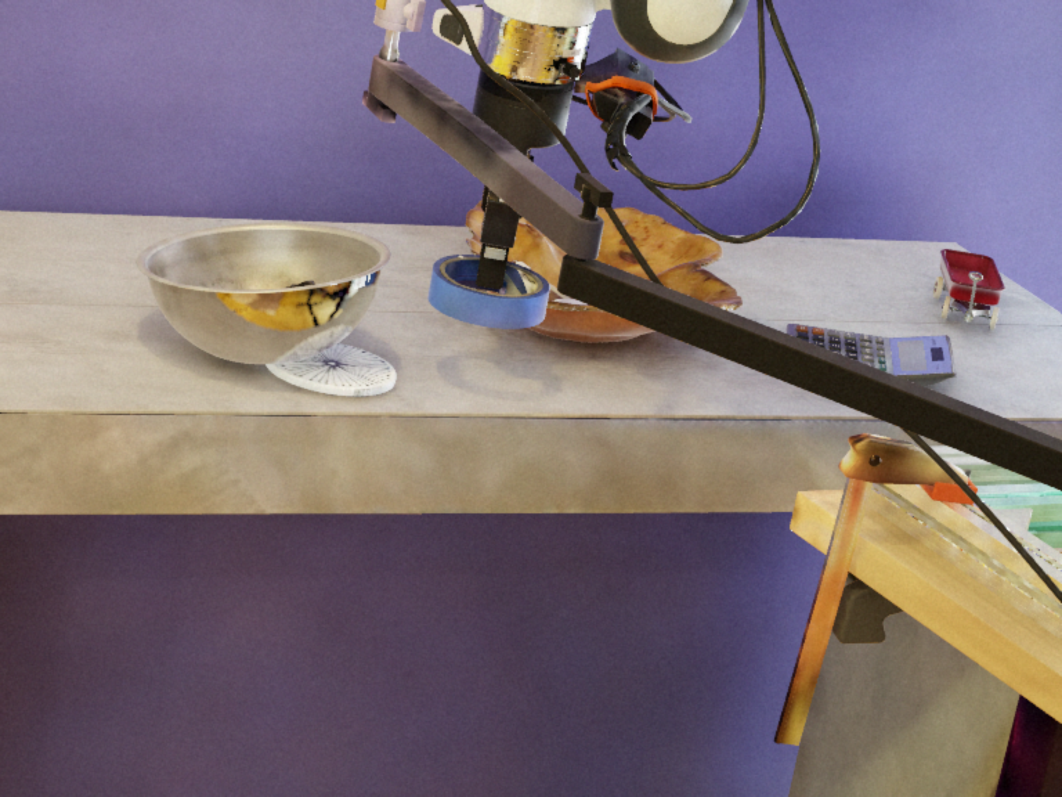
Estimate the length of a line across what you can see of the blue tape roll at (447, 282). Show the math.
True span ≈ 9.4 cm
Edge pixels: (430, 279), (547, 305)
Span in the image = sqrt((547 - 430)^2 + (305 - 279)^2) = 120 px
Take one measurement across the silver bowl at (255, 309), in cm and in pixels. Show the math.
True span ≈ 17.2 cm
Edge pixels: (152, 293), (375, 293)
Span in the image = 375 - 152 = 223 px
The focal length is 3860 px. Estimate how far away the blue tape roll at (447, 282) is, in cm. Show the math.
Distance from the camera = focal length * true span / span in the image = 3860 * 9.4 / 120 = 302.4 cm
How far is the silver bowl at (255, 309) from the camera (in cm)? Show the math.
Distance from the camera = focal length * true span / span in the image = 3860 * 17.2 / 223 = 297.7 cm
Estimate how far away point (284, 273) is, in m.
3.10
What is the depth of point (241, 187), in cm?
336.8
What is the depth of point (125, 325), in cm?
305.0
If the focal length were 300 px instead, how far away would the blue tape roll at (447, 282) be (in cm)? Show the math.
Distance from the camera = focal length * true span / span in the image = 300 * 9.4 / 120 = 23.5 cm
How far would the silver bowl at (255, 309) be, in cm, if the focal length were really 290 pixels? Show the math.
Distance from the camera = focal length * true span / span in the image = 290 * 17.2 / 223 = 22.4 cm
